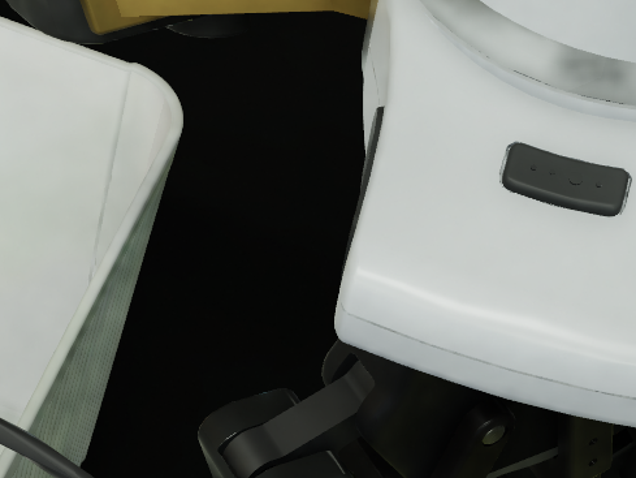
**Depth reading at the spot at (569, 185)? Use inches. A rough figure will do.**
17

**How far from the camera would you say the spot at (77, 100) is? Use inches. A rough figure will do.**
30

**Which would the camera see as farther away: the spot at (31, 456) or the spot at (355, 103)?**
spot at (355, 103)

